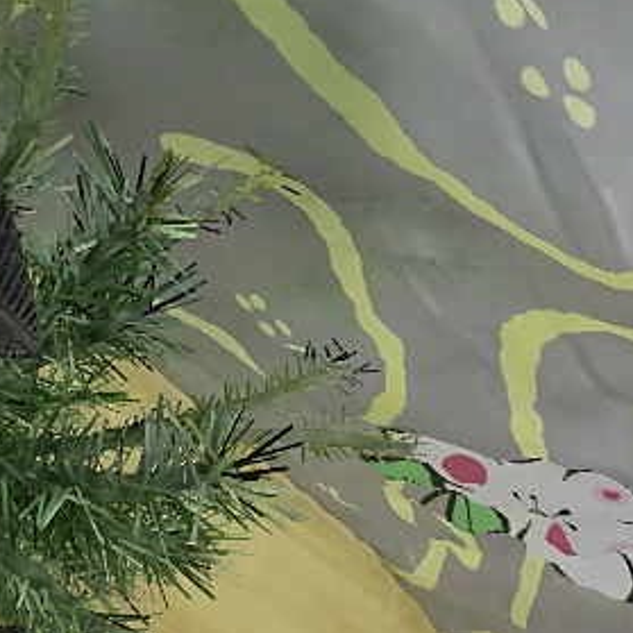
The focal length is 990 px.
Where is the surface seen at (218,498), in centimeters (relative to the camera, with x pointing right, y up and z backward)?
(-2.4, -4.3, -22.9)

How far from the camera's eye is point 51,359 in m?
0.262

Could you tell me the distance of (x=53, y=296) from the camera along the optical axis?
255mm

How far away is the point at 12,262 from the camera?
175 millimetres

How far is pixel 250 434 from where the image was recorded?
1.005 ft

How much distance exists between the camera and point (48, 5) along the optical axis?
222mm

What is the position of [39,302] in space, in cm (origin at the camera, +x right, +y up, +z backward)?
(-7.4, 0.3, -26.2)

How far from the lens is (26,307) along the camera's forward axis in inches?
7.18

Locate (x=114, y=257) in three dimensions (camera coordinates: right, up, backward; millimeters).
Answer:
(-53, 15, -258)

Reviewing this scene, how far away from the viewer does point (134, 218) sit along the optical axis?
0.248m

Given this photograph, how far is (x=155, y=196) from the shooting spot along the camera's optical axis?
0.816 ft

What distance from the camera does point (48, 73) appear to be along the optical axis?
0.237 m
